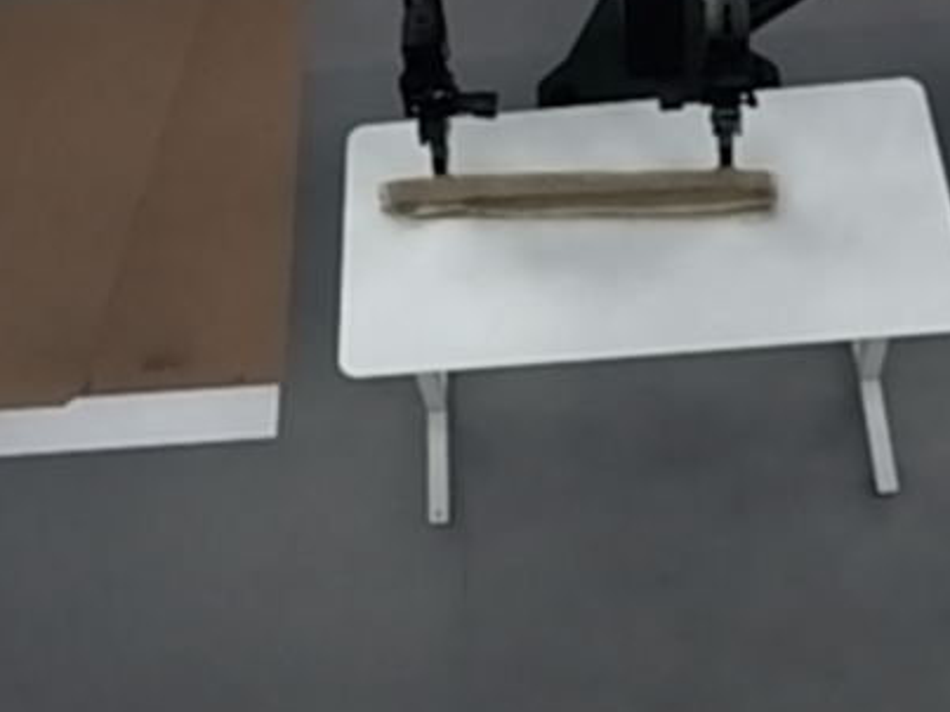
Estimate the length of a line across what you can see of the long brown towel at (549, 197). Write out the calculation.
Physical size ≈ 78.1 cm
Opposite edges: (382, 202), (777, 191)
Size in pixels = √((777 - 382)² + (202 - 191)²) = 395 px
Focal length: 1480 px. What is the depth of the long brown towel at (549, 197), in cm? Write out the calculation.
Depth = focal length × physical size / size in pixels = 1480 × 78.1 / 395 = 292.6 cm
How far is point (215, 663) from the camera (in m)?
3.319
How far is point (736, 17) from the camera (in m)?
2.624
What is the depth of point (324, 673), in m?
3.284
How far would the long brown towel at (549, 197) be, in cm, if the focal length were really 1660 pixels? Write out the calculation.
Depth = focal length × physical size / size in pixels = 1660 × 78.1 / 395 = 328.2 cm
